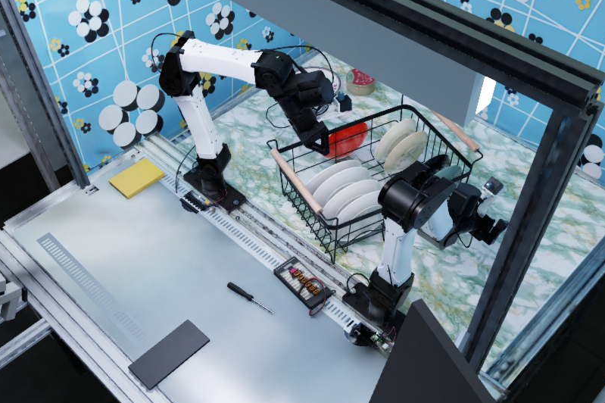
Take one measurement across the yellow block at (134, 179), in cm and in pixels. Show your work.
Physical size: about 13.2 cm
Opposite edges: (117, 190), (155, 166)
Apparent size = sqrt((155 - 117)^2 + (190 - 166)^2) = 45 px
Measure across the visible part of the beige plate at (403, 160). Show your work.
Physical size: about 15.1 cm
Opposite edges: (384, 171), (427, 134)
Apparent size = sqrt((427 - 384)^2 + (171 - 134)^2) = 57 px
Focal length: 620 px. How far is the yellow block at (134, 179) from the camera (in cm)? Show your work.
Depth = focal length * physical size / apparent size = 620 * 13.2 / 45 = 181.9 cm
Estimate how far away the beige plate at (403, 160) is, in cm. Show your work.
Depth = focal length * physical size / apparent size = 620 * 15.1 / 57 = 164.2 cm
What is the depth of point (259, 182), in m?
1.76
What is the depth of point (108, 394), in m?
2.20
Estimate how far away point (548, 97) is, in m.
0.50
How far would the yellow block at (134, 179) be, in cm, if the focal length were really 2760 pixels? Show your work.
Depth = focal length * physical size / apparent size = 2760 * 13.2 / 45 = 809.6 cm
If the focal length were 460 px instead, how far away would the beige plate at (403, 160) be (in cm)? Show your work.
Depth = focal length * physical size / apparent size = 460 * 15.1 / 57 = 121.9 cm
